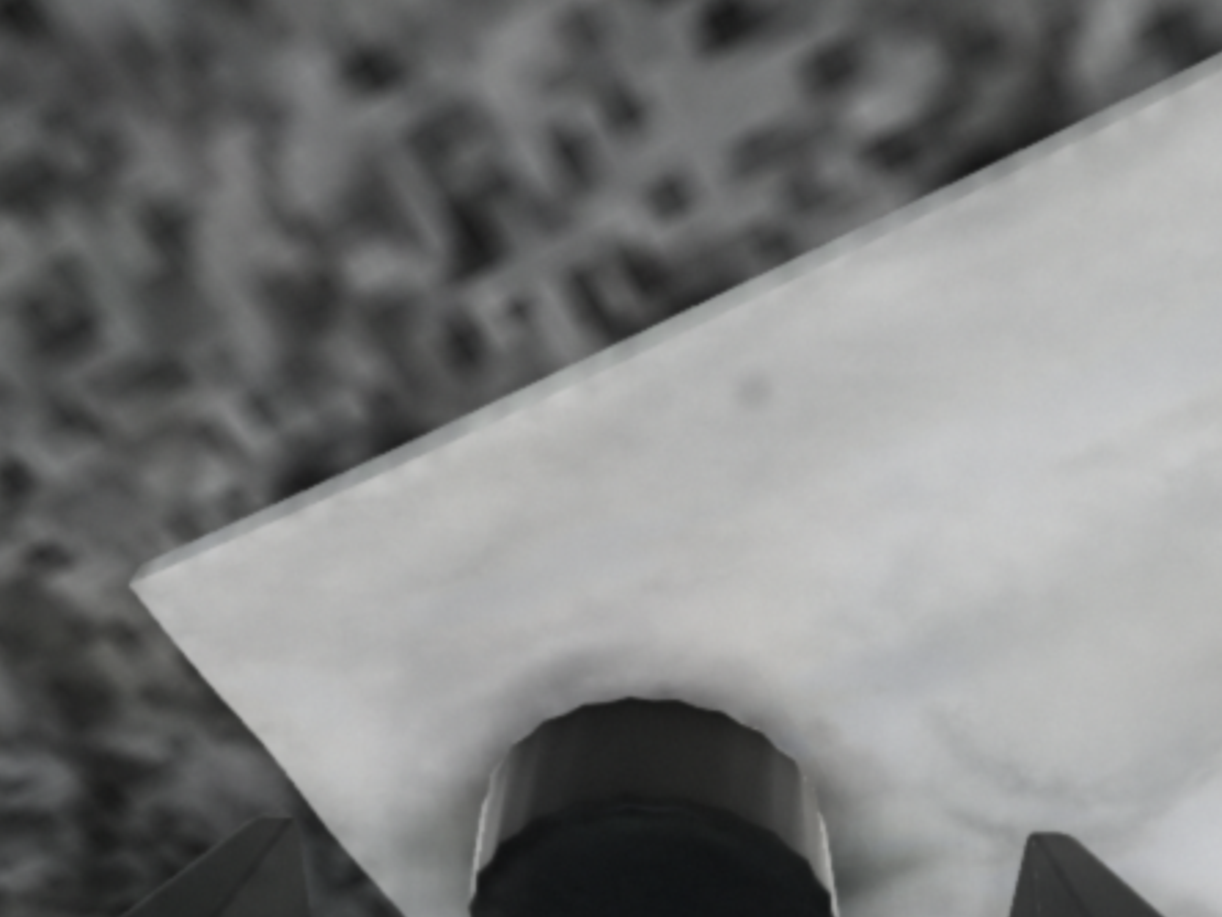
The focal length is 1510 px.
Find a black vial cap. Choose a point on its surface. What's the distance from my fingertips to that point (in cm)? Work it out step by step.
Where the fingertips would meet: pixel (653, 889), depth: about 11.4 cm
Black vial cap: pixel (681, 901), depth: about 10.6 cm
Forward = object depth - fingertip depth = 10.6 - 11.4 = -0.8 cm
Right of the fingertips: about 0.2 cm
Down from the fingertips: about 0.0 cm
Straight-line distance = sqrt(forward^2 + right^2 + down^2) = sqrt((-0.8)^2 + 0.2^2 + 0.0^2) = 0.8 cm
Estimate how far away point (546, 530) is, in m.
0.105
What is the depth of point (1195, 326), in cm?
9.4
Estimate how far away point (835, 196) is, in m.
0.094
